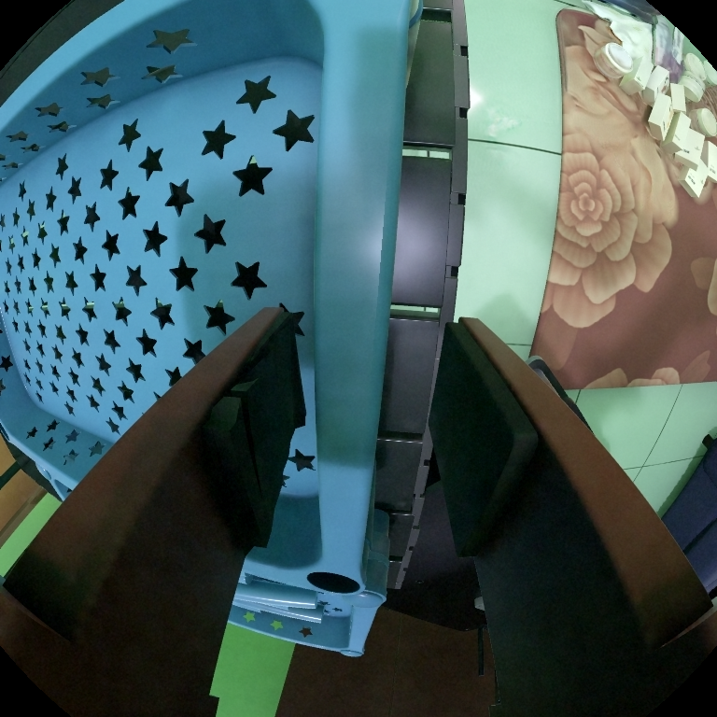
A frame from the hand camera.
1. How far off is the point at (110,411) from whoever took this picture? Give it in inches. A rough figure will do.
5 in
2. How much farther off is the point at (465,260) than the point at (406,297)? Give it in inches. A rough figure will do.
17 in
3. Which one is more distant from the lens: the point at (497,79) or the empty light blue tray at (316,234)?
the point at (497,79)
4. what depth is the point at (485,189) at
Give it in inches. A rough figure will do.
19 in
5. I'd like the distance from the camera to the point at (195,540). Give it in inches. A rough figure will do.
1 in
6. The point at (609,397) is how far from the camera? Give it in inches. A rough figure will do.
24 in
